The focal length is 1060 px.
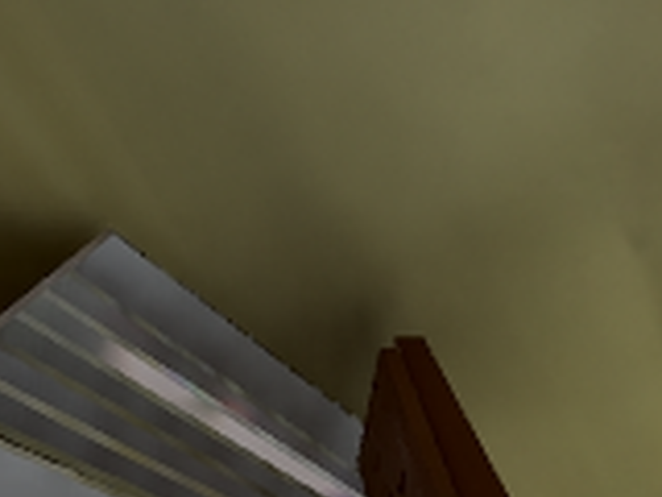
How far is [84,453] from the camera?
0.12 metres

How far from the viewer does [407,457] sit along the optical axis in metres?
0.13

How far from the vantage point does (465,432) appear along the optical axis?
12.9 cm

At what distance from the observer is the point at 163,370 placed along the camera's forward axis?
0.13 m

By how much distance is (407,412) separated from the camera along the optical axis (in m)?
0.13

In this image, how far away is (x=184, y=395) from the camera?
136 mm

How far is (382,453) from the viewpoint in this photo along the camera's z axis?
0.457ft

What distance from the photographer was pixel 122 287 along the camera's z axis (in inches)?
5.36

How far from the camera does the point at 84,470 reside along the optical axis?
0.368 ft
